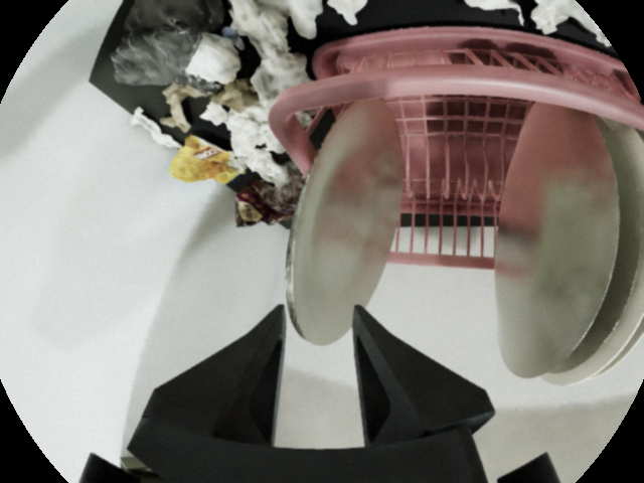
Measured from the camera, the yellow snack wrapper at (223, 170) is 14 in away.
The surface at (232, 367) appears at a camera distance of 2 in.
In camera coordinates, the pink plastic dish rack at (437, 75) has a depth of 3 in.
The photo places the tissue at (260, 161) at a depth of 14 in.
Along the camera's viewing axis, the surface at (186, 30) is 6 in out.
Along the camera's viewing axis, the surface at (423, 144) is 11 in out.
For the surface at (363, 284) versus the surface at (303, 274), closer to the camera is the surface at (303, 274).
